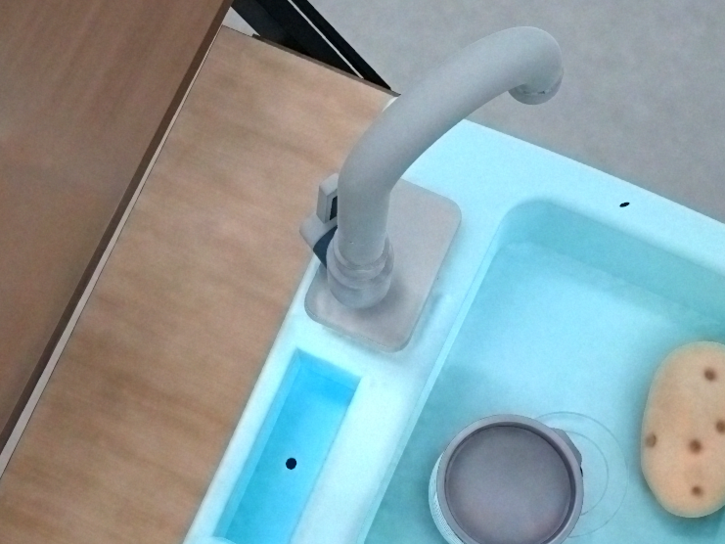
1. Identify whichever of the gray faucet at (341,247) and pixel (607,504) lies farther from the camera.
Pixel (607,504) is more distant.
2. Need depth of pixel (642,190) from the camera.
561 mm from the camera.
3. Which is closer to where the photo was taken from, the can at (432,491) or pixel (445,73)?
That would be pixel (445,73).
4. Could you estimate how far pixel (445,224) is from the camera?
The depth is 546 mm.
